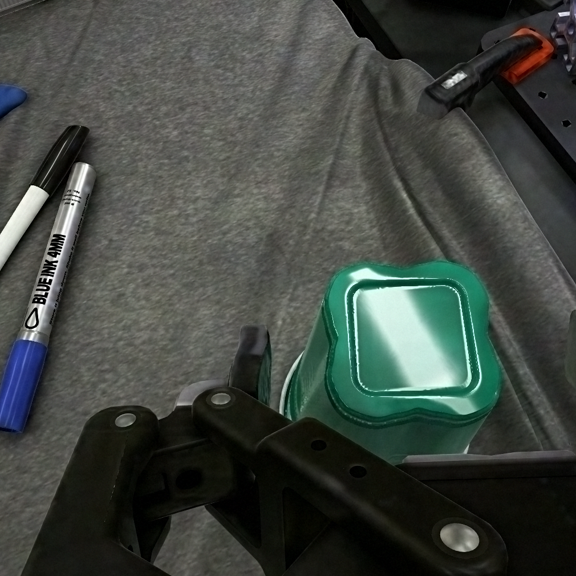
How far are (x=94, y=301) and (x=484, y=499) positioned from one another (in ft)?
0.913

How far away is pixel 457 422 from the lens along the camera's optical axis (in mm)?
175

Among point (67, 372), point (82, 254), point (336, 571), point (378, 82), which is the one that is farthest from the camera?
point (378, 82)

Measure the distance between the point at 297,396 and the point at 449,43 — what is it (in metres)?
0.289

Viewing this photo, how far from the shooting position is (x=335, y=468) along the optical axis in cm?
8.6

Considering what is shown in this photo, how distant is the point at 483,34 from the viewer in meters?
0.403

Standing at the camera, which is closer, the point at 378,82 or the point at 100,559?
the point at 100,559

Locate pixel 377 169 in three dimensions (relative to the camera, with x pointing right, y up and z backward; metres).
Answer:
(0.056, 0.074, -0.349)

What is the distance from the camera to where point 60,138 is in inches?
13.97

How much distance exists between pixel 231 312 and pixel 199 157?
4.42 inches

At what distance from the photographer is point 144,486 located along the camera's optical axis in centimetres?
10.9

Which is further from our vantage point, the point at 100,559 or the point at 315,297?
the point at 315,297

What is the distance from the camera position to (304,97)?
1.251ft

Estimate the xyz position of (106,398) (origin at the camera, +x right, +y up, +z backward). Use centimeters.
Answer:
(-9.8, -6.0, -30.1)

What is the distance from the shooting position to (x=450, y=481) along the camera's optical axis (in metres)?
0.092

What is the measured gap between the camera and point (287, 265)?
1.079 feet

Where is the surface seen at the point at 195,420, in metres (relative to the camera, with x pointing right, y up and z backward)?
(-0.018, -0.026, -0.112)

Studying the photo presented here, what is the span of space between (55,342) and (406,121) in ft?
0.814

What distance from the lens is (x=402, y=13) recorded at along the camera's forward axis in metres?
0.415

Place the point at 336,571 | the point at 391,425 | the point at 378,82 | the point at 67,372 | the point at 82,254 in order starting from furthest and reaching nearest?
the point at 378,82
the point at 82,254
the point at 67,372
the point at 391,425
the point at 336,571

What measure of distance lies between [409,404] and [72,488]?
0.362ft

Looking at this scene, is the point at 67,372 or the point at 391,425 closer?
the point at 391,425

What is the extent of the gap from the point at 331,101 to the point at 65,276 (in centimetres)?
20.4
